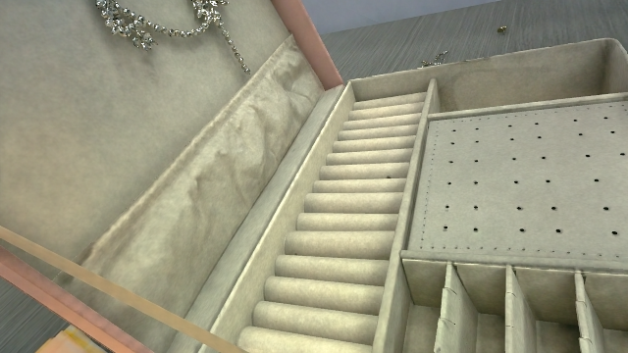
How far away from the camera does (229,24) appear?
0.22m

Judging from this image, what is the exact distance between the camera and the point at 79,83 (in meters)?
0.14

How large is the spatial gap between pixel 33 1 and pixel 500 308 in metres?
0.21

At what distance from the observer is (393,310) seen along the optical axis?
0.13m

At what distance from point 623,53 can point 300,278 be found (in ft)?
0.68

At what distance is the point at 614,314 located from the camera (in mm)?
123

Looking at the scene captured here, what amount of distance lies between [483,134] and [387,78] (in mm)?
98

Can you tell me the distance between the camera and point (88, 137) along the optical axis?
13.8 centimetres

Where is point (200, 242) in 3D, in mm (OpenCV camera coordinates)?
(-53, 31, 163)

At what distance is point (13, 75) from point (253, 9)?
0.506 feet

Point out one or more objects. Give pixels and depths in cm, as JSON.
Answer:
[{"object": "silver jewelry chain", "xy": [119, 28], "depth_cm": 14.6}]

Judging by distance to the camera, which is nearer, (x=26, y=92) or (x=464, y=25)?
(x=26, y=92)

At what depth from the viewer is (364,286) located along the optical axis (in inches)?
5.85

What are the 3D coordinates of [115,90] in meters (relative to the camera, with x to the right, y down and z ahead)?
(-0.085, -0.037, 0.150)

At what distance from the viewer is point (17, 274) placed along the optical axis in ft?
0.32

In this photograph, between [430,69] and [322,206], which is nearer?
[322,206]

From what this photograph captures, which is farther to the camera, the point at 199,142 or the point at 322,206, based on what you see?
the point at 322,206

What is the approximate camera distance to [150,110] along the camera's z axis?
163 millimetres
